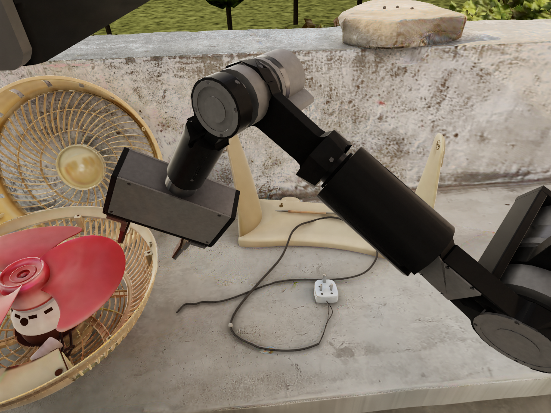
> Which is nearer to the camera, would you say: the tan stone seen at [425, 21] or the point at [41, 15]?
the point at [41, 15]
> Estimate the distance from the camera to the point at [456, 213]. Use millimetres. Don't use digits.
nine hundred twenty-four millimetres
> Hey, which is nearer the camera, the black power cord seen at [249, 292] or the point at [425, 380]?
the point at [425, 380]
> depth of the white plug seen at [330, 290]
Use millimetres. Don't use digits.
seven hundred five millimetres
> Estimate depth: the point at [413, 15]. Use millimetres. Don't use digits.
seven hundred sixty-nine millimetres
> What's the depth of the point at [71, 381] in this frame in millimetres? Don't use digits.
four hundred ninety-two millimetres
> Which lies at a shorter distance from the camera: the point at [540, 180] or the point at [10, 297]?
the point at [10, 297]
> need distance the point at [41, 15] to the point at [425, 380]
Use millimetres. Don't use digits.
six hundred sixty-seven millimetres
